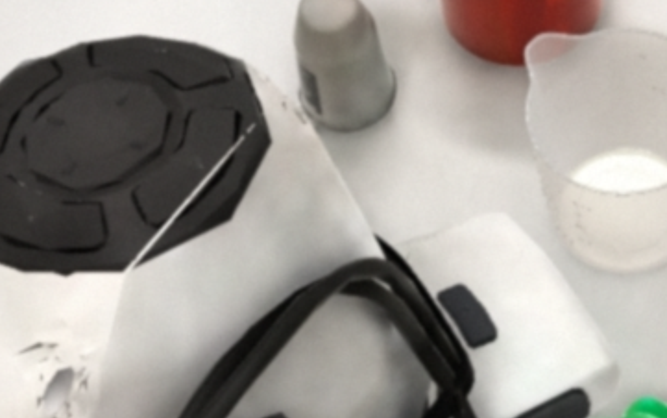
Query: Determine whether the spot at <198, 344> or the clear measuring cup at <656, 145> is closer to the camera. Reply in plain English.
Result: The spot at <198, 344> is closer.
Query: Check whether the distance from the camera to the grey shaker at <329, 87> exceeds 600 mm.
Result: yes
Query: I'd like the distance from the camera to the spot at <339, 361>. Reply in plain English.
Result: Depth: 461 mm.
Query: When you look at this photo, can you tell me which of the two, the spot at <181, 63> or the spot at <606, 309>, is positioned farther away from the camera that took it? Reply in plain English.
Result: The spot at <606, 309> lies farther out.
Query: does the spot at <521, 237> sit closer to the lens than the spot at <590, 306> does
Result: yes
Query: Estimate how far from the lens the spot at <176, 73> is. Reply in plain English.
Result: It's 436 mm away.
